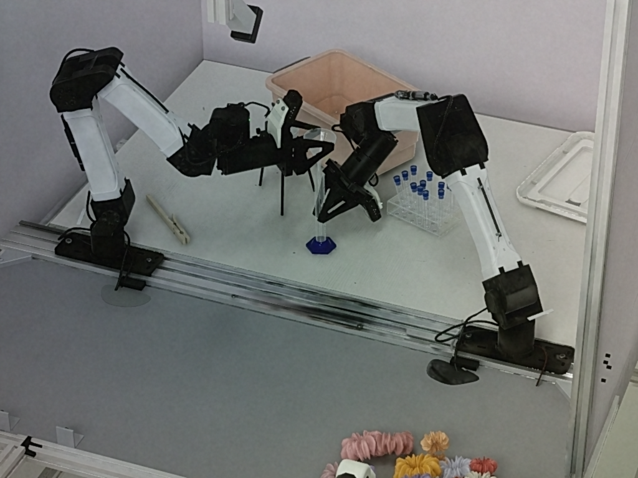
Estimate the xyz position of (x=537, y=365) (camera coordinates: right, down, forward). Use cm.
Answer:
(37.8, 21.9, 322.9)

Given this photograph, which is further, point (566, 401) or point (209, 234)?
point (209, 234)

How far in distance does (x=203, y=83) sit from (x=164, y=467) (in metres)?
1.26

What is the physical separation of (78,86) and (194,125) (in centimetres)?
22.9

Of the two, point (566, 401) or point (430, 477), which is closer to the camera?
point (430, 477)

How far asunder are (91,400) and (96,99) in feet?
1.81

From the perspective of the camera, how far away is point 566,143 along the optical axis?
3844 millimetres

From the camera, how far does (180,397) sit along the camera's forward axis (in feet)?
10.51

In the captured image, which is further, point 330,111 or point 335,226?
point 330,111

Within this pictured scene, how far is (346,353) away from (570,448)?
490mm

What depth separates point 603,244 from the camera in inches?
108.09

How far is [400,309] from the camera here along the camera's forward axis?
3381mm

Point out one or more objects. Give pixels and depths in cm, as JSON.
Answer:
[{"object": "wooden test tube clamp", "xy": [179, 230], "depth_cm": 360.1}, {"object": "clear graduated cylinder", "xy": [324, 243], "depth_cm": 354.8}, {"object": "clear test tube rack", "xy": [455, 213], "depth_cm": 359.8}]

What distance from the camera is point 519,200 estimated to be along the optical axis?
3690 mm

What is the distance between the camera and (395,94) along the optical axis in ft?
11.14

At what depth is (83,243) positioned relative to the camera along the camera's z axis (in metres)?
3.52

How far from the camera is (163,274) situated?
347.4cm

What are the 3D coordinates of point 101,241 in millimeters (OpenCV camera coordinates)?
(-404, 4, 3471)
